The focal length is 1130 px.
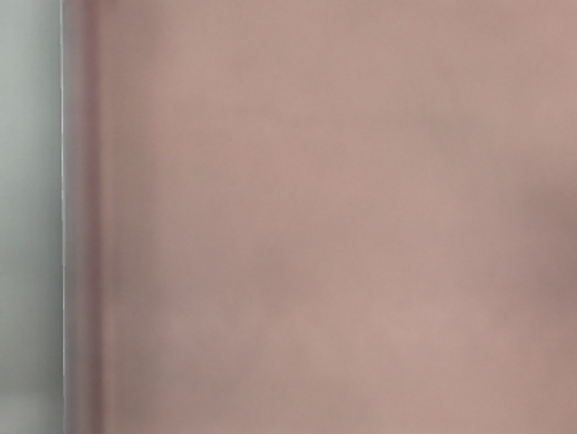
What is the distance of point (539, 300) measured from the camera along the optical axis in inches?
3.95

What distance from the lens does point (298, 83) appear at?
9.9 centimetres

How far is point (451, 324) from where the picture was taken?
0.101 meters

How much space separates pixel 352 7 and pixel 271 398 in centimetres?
3.6

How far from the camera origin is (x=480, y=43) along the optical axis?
0.319 feet

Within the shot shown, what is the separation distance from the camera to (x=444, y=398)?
10.3cm

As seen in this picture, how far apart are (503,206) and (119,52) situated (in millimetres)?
36

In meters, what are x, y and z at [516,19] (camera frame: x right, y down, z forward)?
(0.020, -0.017, 0.097)

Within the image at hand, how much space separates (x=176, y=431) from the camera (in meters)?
0.105

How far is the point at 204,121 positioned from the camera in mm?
100

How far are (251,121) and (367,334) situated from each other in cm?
2.2

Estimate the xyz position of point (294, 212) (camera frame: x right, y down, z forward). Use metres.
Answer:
(0.001, 0.000, 0.101)

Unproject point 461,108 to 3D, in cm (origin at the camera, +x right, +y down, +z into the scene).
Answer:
(1.5, -1.0, 9.8)

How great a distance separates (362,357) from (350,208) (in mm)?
14

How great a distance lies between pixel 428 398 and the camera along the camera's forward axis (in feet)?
0.337

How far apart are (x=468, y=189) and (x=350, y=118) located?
1.2 cm

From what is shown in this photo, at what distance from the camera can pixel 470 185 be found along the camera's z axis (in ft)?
0.326
